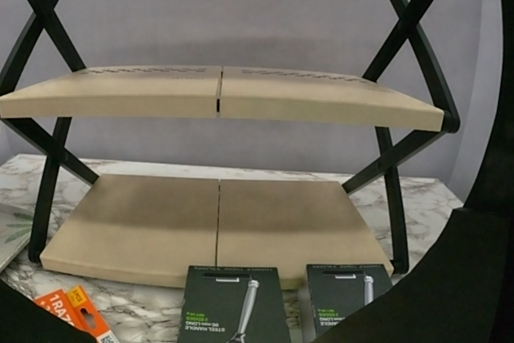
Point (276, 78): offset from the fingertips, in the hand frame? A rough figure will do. 7 cm right, 16 cm up, 26 cm forward.
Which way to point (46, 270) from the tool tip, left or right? Left.
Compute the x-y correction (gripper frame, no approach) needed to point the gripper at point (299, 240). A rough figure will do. 11 cm right, 4 cm down.
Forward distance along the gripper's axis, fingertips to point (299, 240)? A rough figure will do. Around 31 cm.
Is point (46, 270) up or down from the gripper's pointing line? Down.
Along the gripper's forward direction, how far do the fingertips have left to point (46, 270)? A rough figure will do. Around 26 cm.
